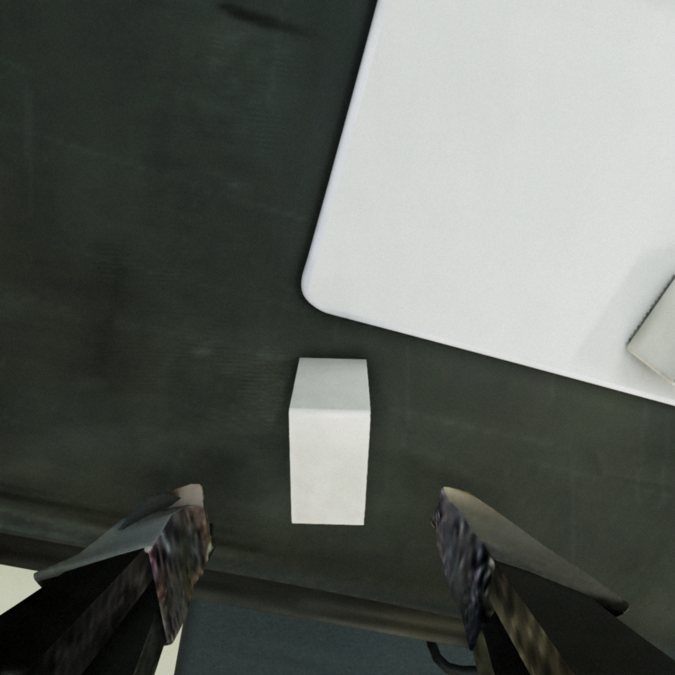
**sideways offset the point at (646, 457) vs gripper
Use meters.**
0.112 m to the right

**sideways offset the point at (394, 451) vs gripper
Use meters.**
0.023 m to the right

**sideways offset the point at (399, 605) vs gripper
Use meters.**
0.028 m to the right

